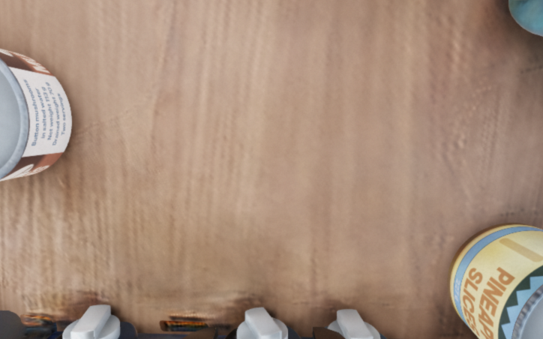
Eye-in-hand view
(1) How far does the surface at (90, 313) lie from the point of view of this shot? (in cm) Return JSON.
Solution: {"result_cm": 17.9}
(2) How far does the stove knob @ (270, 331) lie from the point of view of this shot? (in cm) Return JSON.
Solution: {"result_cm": 16.1}
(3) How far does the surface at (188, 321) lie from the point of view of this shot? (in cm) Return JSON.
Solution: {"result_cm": 19.2}
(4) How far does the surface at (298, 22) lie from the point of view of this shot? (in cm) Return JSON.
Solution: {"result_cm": 16.8}
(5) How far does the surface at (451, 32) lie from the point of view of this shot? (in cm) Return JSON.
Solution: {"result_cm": 16.5}
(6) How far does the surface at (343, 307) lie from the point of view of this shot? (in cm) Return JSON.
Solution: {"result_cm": 18.5}
